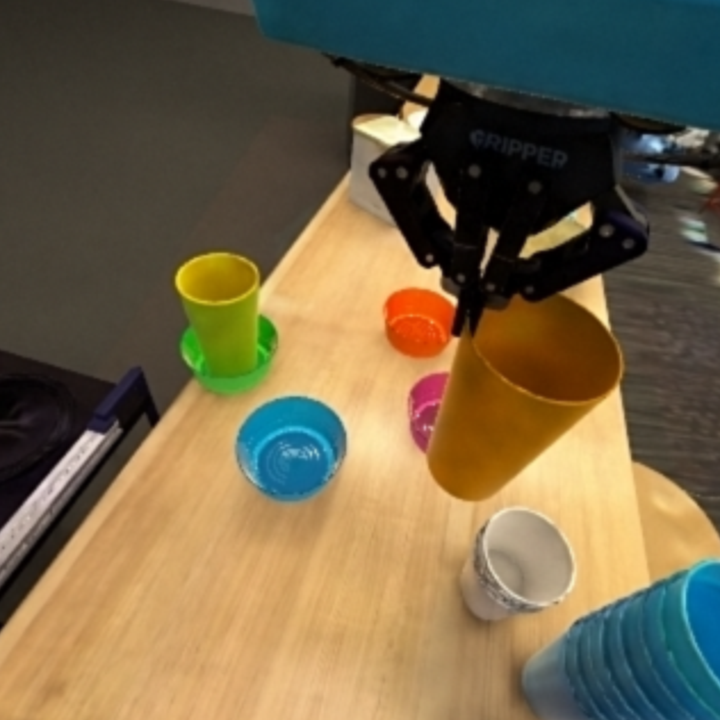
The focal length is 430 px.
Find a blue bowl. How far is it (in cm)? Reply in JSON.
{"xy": [299, 434], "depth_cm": 53.7}
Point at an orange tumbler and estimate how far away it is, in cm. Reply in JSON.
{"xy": [509, 418], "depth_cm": 22.8}
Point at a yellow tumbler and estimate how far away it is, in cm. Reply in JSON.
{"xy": [201, 274], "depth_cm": 51.7}
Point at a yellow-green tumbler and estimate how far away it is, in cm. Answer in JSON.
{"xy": [228, 324], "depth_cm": 48.7}
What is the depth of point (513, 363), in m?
0.311
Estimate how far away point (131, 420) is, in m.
0.643
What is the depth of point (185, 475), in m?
0.484
